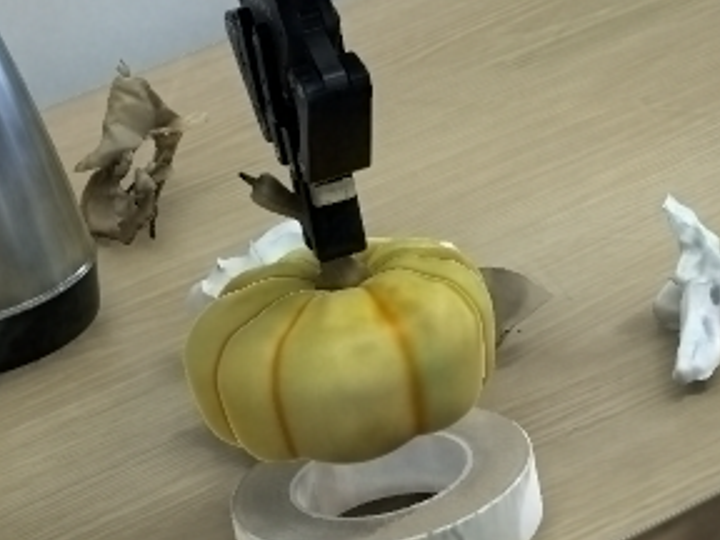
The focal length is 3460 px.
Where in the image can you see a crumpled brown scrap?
(133,103)

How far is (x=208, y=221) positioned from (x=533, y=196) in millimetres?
181

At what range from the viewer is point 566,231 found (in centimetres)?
176.5

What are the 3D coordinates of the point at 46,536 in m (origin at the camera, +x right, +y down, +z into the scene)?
(-0.140, 0.119, 1.550)

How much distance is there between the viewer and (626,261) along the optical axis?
171.5 cm

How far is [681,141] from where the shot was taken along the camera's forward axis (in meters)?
1.851

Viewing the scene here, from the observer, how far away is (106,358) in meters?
1.723

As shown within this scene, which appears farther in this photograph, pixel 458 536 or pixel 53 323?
pixel 53 323

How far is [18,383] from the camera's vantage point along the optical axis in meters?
1.714

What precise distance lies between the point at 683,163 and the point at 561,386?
0.263 metres

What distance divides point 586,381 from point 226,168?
0.404m

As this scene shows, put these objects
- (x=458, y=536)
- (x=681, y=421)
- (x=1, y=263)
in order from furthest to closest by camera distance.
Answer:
1. (x=1, y=263)
2. (x=681, y=421)
3. (x=458, y=536)

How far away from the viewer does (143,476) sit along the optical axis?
62.55 inches

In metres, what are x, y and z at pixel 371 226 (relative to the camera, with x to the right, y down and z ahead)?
(0.006, -0.023, 1.820)

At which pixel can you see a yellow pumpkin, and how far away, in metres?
(288, 368), 1.395 metres

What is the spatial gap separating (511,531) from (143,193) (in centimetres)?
47.6

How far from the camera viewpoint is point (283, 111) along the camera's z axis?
139.7cm

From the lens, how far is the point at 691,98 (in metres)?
1.908

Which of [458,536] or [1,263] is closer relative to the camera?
[458,536]
